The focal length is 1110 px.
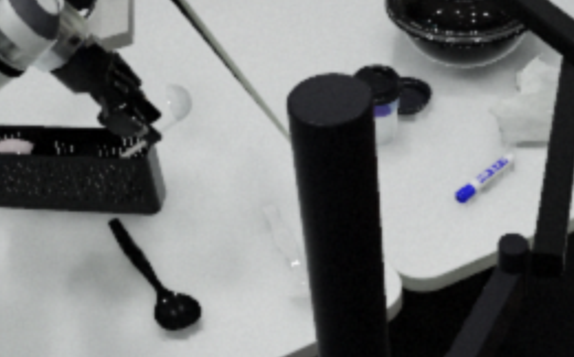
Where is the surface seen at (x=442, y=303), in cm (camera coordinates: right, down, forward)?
(33.1, 26.5, 236.1)

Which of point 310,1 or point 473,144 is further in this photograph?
point 310,1

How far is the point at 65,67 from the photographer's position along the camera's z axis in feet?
4.580

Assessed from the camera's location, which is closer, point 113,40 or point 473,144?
point 113,40

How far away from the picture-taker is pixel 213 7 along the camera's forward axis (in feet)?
6.504

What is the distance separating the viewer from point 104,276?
151.0 centimetres

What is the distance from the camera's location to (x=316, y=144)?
43.4cm

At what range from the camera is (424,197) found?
156.6 cm

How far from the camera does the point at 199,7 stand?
6.517ft

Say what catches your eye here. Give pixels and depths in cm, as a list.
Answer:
- long black container (73, 190): 158.3 cm
- black spoon (186, 309): 144.3 cm
- black bowl (482, 49): 171.0 cm

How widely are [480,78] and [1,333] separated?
825 millimetres

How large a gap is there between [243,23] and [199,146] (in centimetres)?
33.2

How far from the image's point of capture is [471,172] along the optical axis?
1595 mm

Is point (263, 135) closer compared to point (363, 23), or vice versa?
point (263, 135)

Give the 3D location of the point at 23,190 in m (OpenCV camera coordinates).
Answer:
(-0.376, 0.017, 1.601)

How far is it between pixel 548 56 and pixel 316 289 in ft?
4.515

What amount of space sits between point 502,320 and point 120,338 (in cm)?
76.7

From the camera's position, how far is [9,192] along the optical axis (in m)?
1.641
